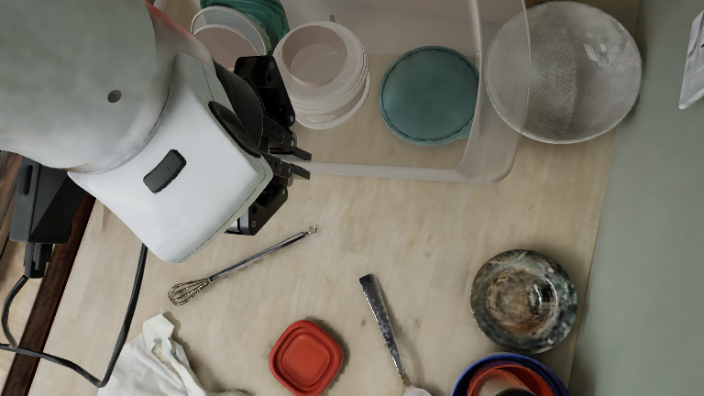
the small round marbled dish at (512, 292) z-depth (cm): 49
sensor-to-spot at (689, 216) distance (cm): 31
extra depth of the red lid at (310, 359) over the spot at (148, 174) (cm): 28
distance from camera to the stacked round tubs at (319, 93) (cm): 48
